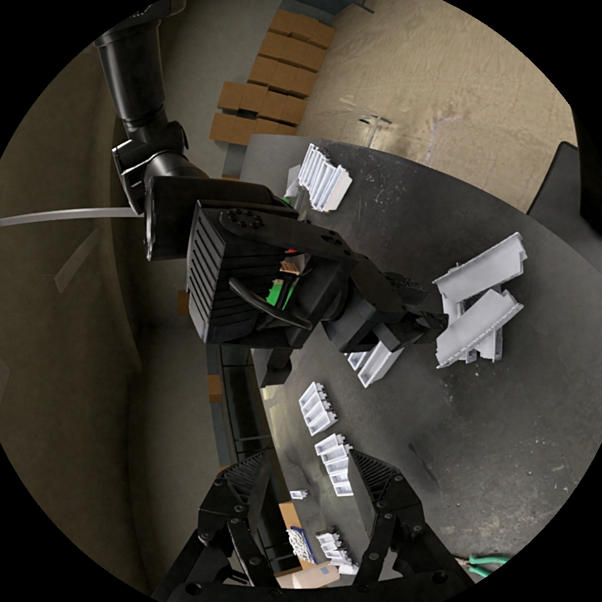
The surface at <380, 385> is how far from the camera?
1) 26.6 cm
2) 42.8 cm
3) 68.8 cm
2) 42.8 cm
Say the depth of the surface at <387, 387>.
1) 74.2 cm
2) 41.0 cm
2) 41.0 cm
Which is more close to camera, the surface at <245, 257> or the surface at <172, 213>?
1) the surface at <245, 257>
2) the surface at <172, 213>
1) the surface at <245, 257>
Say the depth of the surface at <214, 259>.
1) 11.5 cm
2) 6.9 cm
1) 11.5 cm
